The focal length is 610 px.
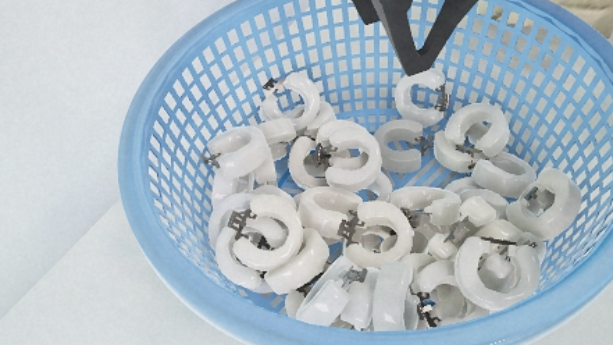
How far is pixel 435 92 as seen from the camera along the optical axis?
443mm

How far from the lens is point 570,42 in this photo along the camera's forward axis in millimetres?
353

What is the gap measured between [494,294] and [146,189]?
0.180 meters

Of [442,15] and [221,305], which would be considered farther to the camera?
[442,15]

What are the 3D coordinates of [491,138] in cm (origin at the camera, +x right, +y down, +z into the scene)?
(12.0, -2.2, 39.2)

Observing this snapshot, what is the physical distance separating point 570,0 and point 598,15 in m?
0.026

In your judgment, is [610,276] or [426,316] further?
[426,316]

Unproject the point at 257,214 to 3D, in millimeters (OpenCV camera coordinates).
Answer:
(-27, 24, 341)

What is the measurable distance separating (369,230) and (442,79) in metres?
0.133

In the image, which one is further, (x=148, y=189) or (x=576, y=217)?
(x=576, y=217)

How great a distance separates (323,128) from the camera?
40.0 cm

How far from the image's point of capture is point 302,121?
41.9 centimetres

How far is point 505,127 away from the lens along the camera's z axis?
1.288 feet

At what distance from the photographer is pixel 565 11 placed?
361mm

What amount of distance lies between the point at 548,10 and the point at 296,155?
180 millimetres

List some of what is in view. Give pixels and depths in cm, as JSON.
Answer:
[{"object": "float", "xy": [427, 114], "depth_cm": 43.1}]

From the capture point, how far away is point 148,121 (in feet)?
1.103

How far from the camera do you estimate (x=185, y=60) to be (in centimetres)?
37.1
